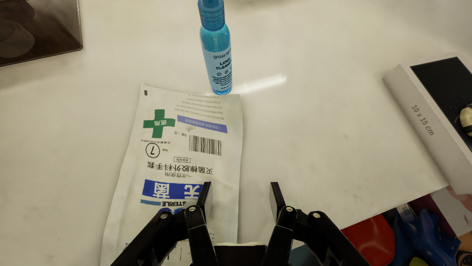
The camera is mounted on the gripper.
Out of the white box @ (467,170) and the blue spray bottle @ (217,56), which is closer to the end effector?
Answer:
The blue spray bottle
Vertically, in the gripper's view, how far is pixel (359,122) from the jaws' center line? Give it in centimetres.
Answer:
Up: 5.3 cm
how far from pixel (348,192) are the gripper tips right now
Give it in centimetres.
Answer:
12.8 cm
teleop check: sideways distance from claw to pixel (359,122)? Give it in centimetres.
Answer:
Right: 16.1 cm
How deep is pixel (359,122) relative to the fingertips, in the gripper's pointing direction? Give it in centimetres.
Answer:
7.6 cm
